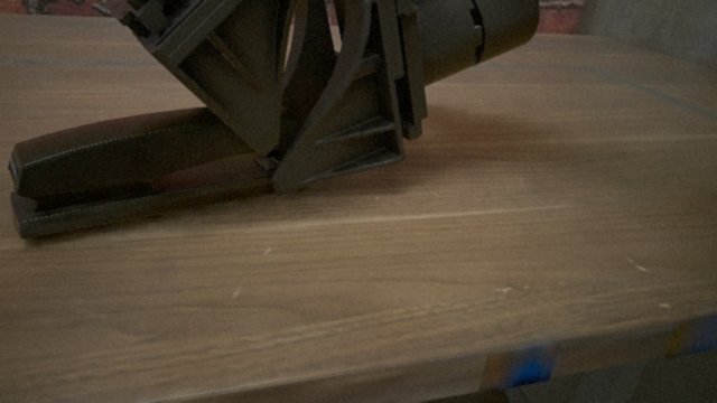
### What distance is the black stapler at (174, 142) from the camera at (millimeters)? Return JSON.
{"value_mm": 283}

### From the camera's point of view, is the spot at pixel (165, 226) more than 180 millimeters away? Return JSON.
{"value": true}

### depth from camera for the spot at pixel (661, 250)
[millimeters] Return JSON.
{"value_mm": 311}

